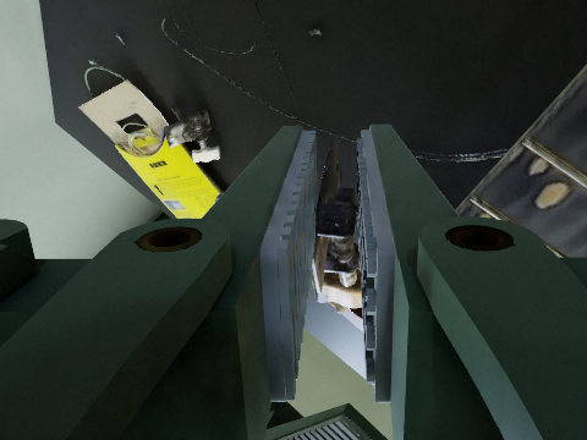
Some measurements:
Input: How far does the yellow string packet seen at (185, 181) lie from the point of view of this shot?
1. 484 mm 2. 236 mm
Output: 1
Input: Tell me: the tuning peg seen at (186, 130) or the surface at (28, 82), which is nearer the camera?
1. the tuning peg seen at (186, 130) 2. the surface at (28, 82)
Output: 1
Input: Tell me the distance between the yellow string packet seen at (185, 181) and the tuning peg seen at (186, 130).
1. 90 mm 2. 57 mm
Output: 1
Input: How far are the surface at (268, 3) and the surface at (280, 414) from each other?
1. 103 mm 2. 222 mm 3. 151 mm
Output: 2
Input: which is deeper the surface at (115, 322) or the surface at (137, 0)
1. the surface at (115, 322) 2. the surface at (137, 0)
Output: 2
